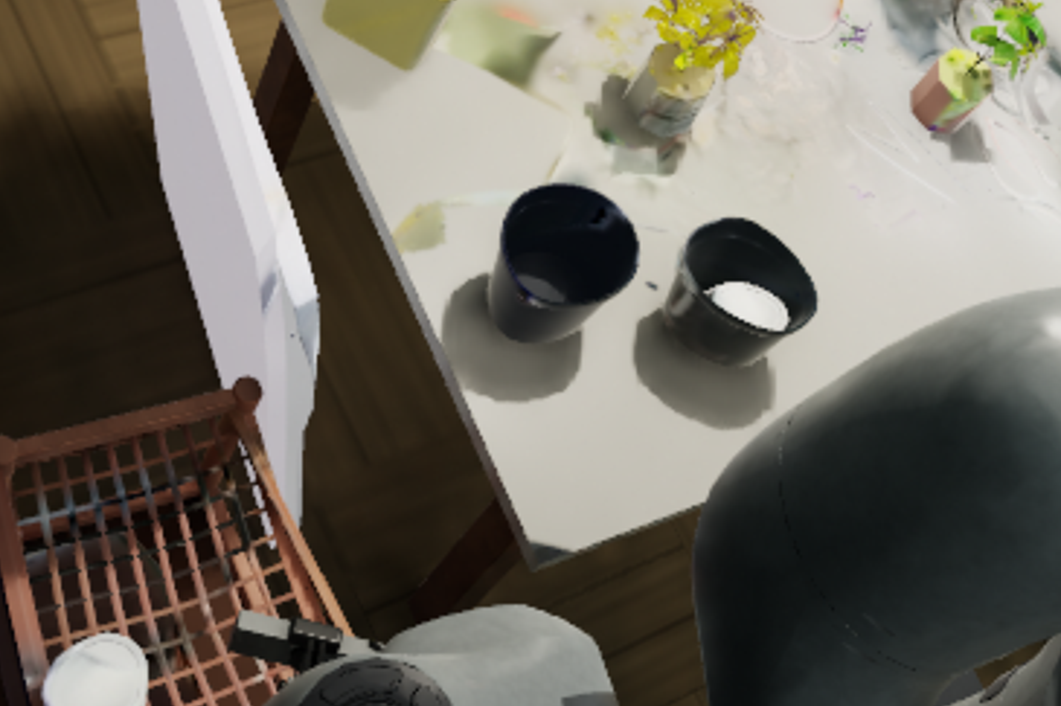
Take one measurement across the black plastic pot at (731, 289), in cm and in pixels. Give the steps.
True size ~ 10.2 cm
Opposite edges: (671, 333), (790, 248)
Apparent size = sqrt((790 - 671)**2 + (333 - 248)**2) = 146 px
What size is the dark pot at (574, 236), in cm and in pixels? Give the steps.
True size ~ 10.3 cm
Opposite edges: (563, 183), (563, 336)
Apparent size = 336 - 183 = 153 px
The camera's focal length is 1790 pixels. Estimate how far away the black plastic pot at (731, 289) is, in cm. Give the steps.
Distance = focal length * true size / apparent size = 1790 * 10.2 / 146 = 125.1 cm
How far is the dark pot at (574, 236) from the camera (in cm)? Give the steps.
Distance = focal length * true size / apparent size = 1790 * 10.3 / 153 = 120.5 cm
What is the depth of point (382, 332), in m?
1.637
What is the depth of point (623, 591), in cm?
159.0
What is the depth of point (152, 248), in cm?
160.3
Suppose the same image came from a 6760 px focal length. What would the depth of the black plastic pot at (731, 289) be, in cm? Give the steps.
Distance = focal length * true size / apparent size = 6760 * 10.2 / 146 = 472.3 cm
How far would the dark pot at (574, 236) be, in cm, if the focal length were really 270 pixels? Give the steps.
Distance = focal length * true size / apparent size = 270 * 10.3 / 153 = 18.2 cm
